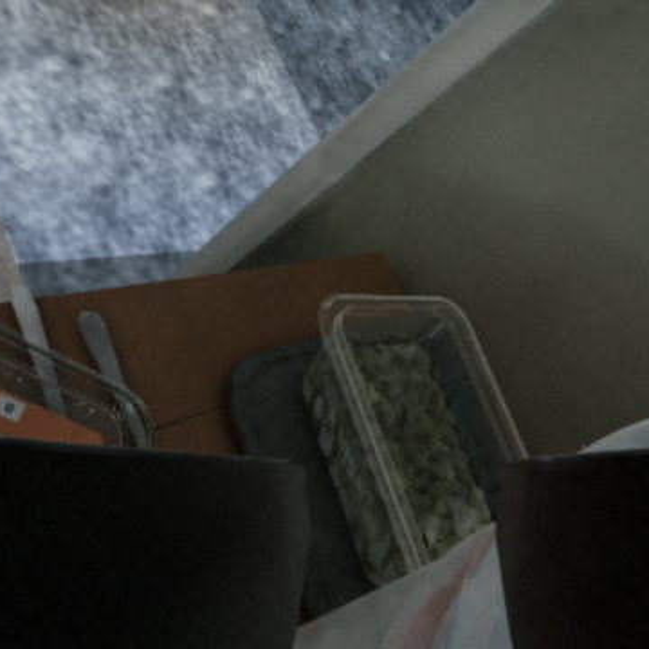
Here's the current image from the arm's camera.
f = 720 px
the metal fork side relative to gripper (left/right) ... Left.
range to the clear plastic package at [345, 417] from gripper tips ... 33 centimeters.
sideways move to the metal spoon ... 16 centimeters to the left.
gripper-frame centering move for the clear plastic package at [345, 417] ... 3 centimeters to the left / 19 centimeters down.
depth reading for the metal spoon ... 37 centimeters.
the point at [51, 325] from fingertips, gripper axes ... 17 centimeters to the left / 12 centimeters down / 24 centimeters forward.
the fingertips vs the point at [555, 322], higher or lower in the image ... Lower.
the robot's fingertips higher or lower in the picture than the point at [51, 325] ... Lower.
